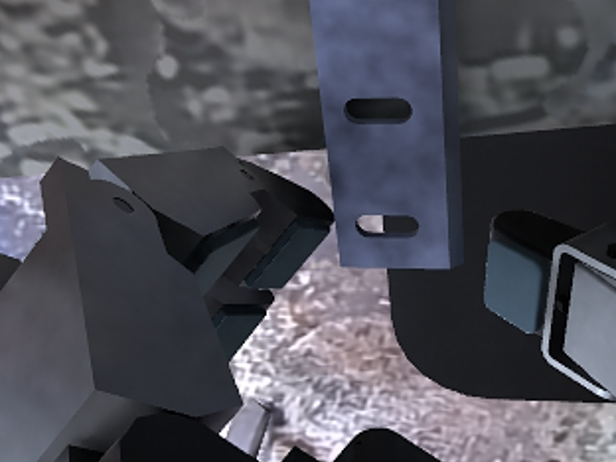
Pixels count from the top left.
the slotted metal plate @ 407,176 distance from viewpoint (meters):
0.20
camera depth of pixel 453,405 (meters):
1.20
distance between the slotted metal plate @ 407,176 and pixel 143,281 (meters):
0.09
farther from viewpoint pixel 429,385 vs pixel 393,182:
pixel 429,385
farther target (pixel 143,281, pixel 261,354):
pixel 261,354
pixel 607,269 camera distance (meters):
0.18
